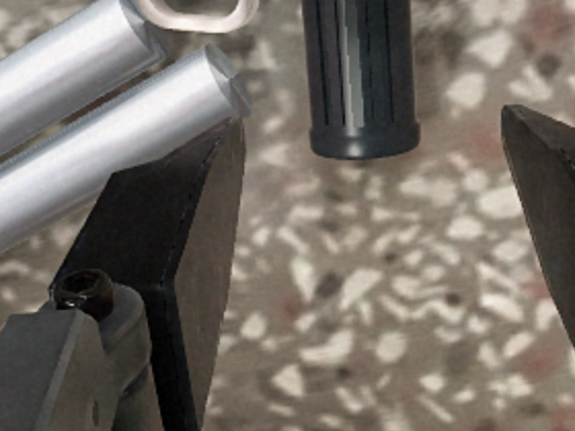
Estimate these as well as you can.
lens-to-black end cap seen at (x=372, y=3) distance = 174mm
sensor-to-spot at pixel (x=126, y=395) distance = 76mm
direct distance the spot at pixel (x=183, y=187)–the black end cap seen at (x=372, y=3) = 92mm
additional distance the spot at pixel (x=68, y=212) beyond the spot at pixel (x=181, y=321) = 132mm
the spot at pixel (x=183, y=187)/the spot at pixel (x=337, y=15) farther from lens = the spot at pixel (x=337, y=15)
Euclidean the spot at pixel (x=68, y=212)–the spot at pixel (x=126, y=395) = 148mm
